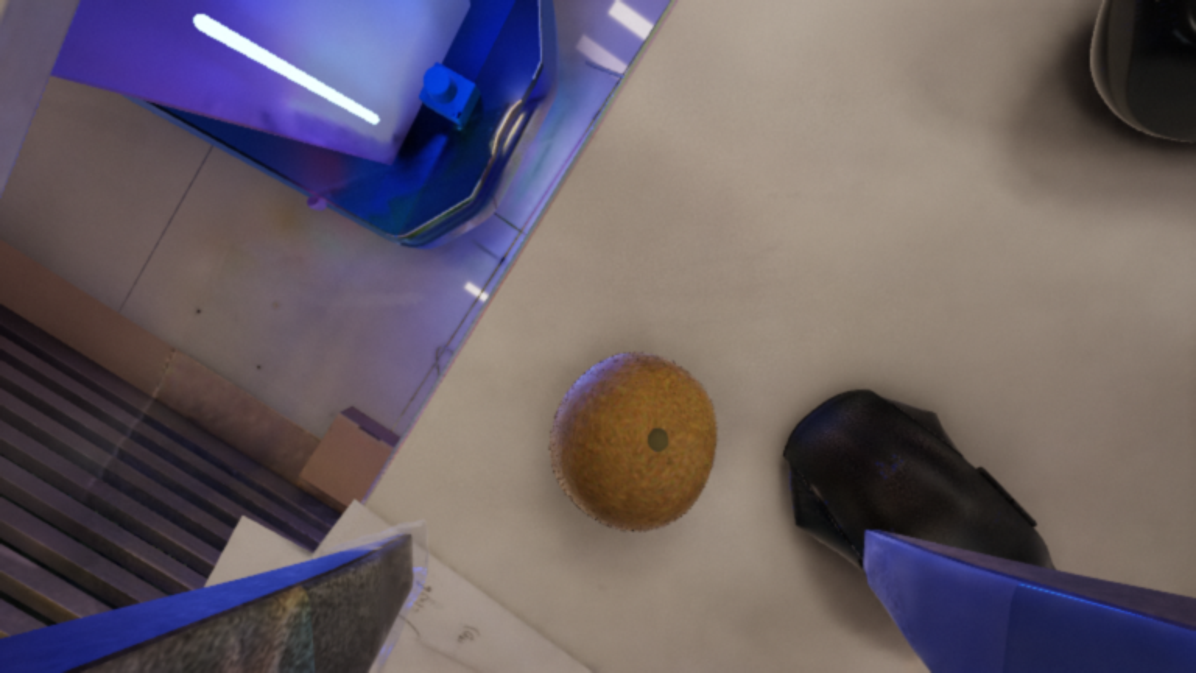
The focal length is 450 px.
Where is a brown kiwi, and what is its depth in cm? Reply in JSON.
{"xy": [647, 444], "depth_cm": 12.1}
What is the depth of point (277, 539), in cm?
19.3
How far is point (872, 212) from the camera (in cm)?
17.8
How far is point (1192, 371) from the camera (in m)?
0.184
